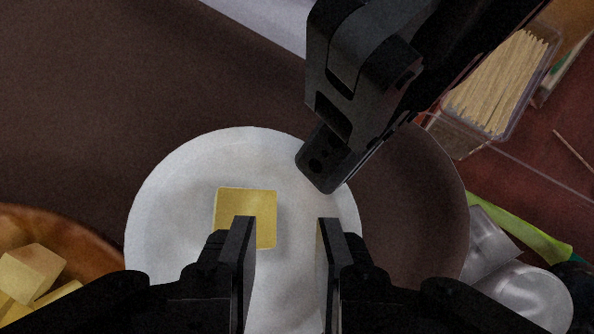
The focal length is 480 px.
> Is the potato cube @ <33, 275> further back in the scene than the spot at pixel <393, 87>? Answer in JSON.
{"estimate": true}
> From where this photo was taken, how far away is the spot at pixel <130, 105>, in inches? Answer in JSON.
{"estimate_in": 10.6}
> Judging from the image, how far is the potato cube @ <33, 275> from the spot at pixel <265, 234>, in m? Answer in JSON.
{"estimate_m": 0.103}
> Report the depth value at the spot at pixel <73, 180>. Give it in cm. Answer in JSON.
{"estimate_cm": 25.4}
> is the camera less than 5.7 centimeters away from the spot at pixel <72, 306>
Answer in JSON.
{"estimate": false}
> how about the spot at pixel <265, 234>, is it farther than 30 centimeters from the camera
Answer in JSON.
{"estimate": false}
